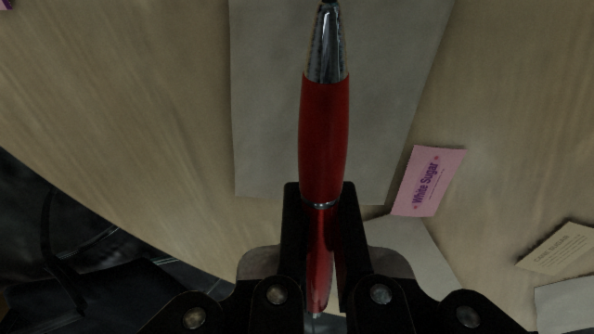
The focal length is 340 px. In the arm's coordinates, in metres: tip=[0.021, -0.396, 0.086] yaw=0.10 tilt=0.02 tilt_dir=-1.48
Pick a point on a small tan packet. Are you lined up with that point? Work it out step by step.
Small tan packet: pixel (544, 263)
Where the gripper would land: (310, 88)
Error right in the picture ≈ 0.202 m
Error up in the picture ≈ -0.160 m
Picture right, in the arm's axes = (cos(yaw), sin(yaw)) = (cos(0.10), sin(0.10)) = (0.995, 0.100)
Picture up, in the arm's axes = (-sin(yaw), cos(yaw)) = (-0.100, 0.995)
Move = error right × picture right + error up × picture up = 0.202 × (0.995, 0.100) + (-0.160) × (-0.100, 0.995) = (0.217, -0.139) m
New position = tip + move = (0.021, -0.396) + (0.217, -0.139) = (0.238, -0.535) m
Distance to move = √(0.217² + (-0.139)²) = 0.258 m
Lined up (within 0.02 m)? 0.258 ≥ 0.02, so no
